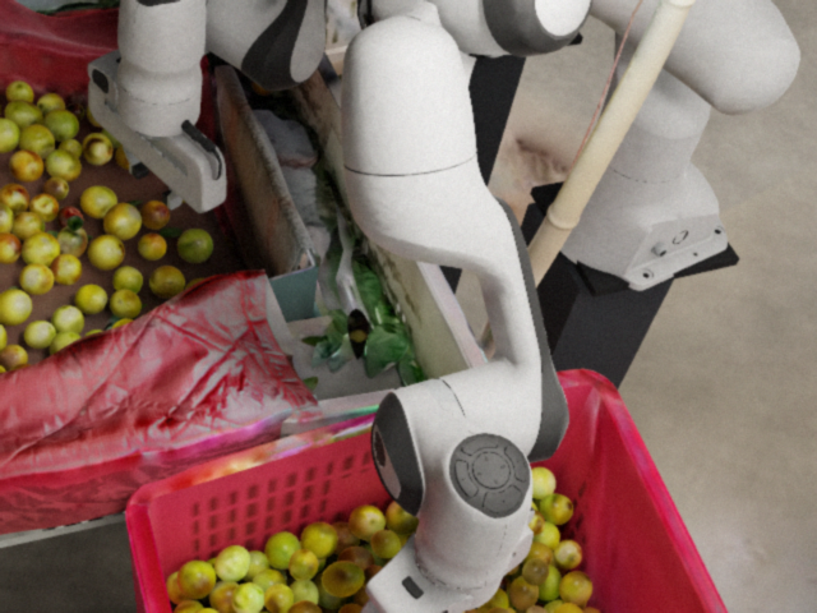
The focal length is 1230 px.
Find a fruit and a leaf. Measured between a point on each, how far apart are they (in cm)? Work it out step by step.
Fruit: at (151, 213), depth ≈ 144.8 cm
Leaf: at (386, 353), depth ≈ 142.4 cm
Gap in the image plane ≈ 32.2 cm
Depth gap = 144.8 − 142.4 = 2.4 cm
Distance = √(gap in the image plane² + depth gap²) = √(32.2² + 2.4²) = 32.3 cm
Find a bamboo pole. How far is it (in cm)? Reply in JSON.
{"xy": [638, 79], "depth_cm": 99.2}
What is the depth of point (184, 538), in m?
1.260
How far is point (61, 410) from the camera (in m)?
1.184
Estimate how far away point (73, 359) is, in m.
1.204
